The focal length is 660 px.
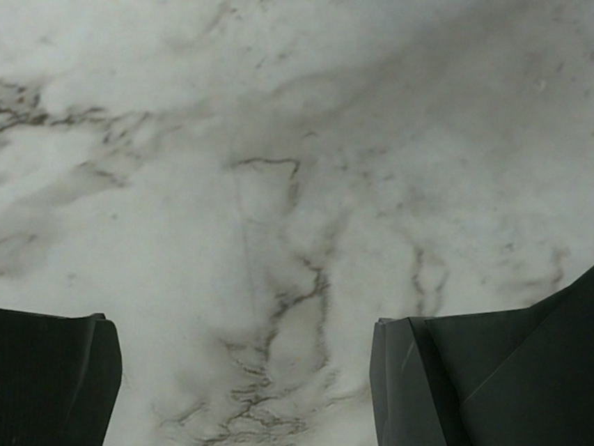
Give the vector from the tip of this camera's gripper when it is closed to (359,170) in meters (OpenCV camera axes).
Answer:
(0.023, -0.026, 0.047)

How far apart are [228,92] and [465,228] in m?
0.064

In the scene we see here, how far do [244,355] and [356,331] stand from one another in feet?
0.092

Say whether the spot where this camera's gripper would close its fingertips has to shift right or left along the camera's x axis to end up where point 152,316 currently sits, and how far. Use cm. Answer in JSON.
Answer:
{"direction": "left", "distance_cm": 2.7}

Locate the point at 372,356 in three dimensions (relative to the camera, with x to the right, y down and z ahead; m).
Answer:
(0.013, 0.023, 0.112)

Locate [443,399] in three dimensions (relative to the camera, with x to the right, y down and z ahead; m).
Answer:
(0.014, 0.017, 0.063)

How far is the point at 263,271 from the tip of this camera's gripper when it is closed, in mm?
52

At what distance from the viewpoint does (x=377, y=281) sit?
0.516 feet

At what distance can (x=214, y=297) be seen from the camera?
160 millimetres

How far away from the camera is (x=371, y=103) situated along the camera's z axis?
15.2 cm

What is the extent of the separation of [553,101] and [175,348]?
10.7 centimetres

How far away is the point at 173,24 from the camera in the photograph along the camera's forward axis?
151 millimetres

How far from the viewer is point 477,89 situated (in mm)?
150

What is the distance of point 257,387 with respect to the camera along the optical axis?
0.163 meters

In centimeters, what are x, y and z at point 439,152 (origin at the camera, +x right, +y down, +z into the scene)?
(3.3, -1.6, 15.2)

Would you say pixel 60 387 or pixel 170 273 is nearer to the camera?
pixel 60 387

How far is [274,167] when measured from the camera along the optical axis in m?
0.155

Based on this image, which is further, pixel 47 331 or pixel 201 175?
pixel 201 175

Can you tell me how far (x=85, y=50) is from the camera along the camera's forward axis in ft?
0.502

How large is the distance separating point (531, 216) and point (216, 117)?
0.253ft

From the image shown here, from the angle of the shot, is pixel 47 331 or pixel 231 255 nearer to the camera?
pixel 47 331

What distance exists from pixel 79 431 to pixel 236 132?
0.081 m

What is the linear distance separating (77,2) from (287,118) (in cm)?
5.6

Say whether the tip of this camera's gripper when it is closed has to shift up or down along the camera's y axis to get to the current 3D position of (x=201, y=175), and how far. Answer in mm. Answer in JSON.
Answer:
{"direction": "up", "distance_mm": 25}

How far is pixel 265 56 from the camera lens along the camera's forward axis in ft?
0.496
